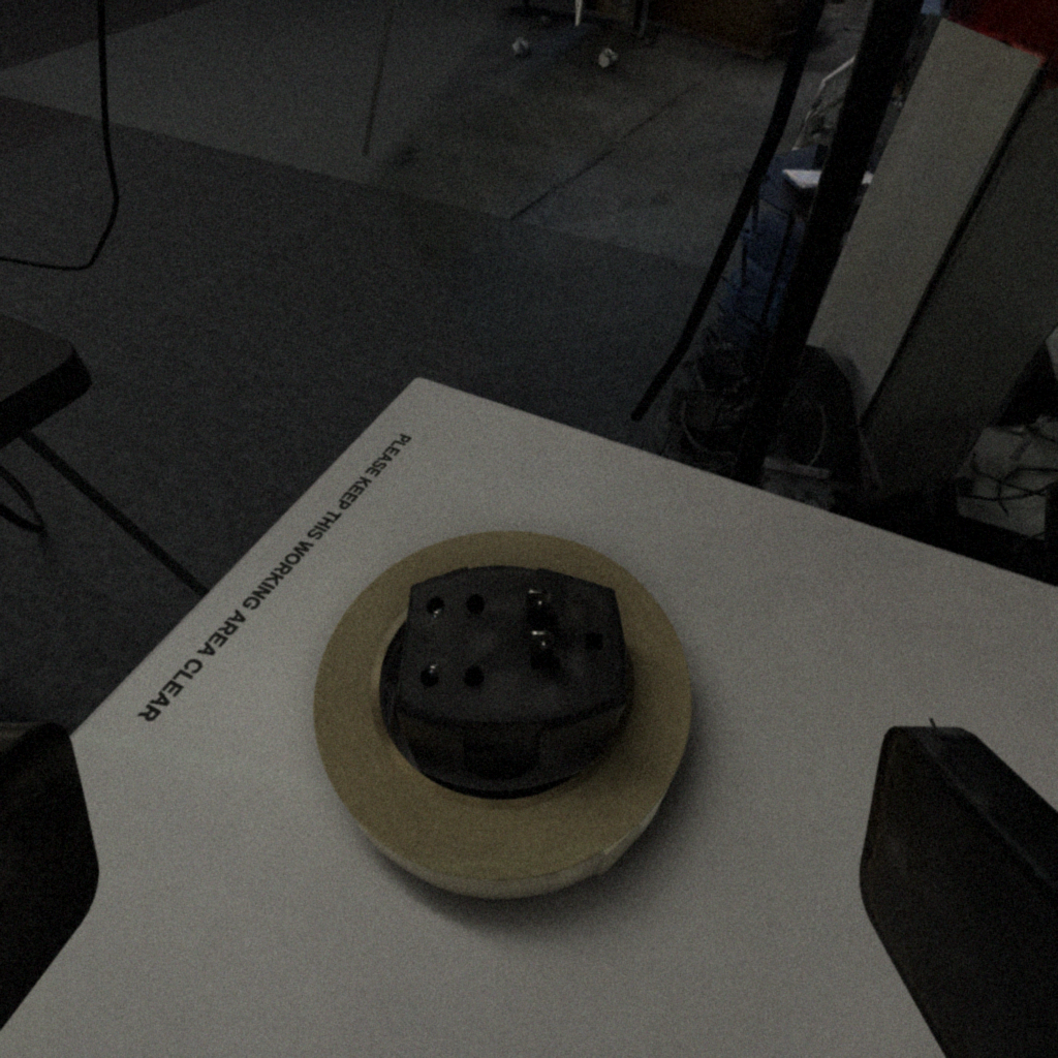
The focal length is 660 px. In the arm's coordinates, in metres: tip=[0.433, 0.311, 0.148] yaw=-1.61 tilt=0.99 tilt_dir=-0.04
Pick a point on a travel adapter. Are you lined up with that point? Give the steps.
Travel adapter: at (556, 673)
Spot straight below the gripper: (507, 936)
Error right in the image ≈ 0.014 m
Error up in the image ≈ 0.054 m
Image right, in the arm's axes = (cos(yaw), sin(yaw)) = (cos(-1.61), sin(-1.61)) = (-0.039, -0.999)
Image up, in the arm's axes = (-sin(yaw), cos(yaw)) = (0.999, -0.039)
Move = error right × image right + error up × image up = 0.014 × (-0.039, -0.999) + 0.054 × (0.999, -0.039) = (0.053, -0.016) m
New position = tip + move = (0.433, 0.311) + (0.053, -0.016) = (0.486, 0.295) m
Length of the move = √(0.053² + (-0.016)²) = 0.055 m
Lined up (within 0.02 m)? 0.055 ≥ 0.02, so no
